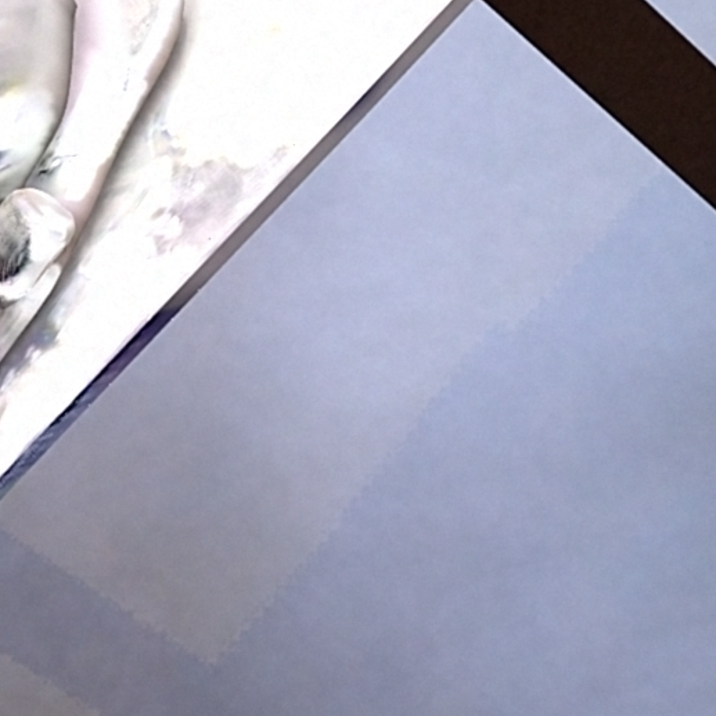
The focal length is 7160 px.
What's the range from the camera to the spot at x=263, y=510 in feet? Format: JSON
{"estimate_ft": 9.7}
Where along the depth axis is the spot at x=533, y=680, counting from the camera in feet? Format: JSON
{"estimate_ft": 9.4}
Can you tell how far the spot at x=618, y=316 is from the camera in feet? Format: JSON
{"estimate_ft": 9.5}
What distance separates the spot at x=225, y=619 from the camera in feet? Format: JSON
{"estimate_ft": 9.7}
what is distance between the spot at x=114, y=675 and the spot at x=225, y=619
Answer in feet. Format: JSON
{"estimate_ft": 0.2}
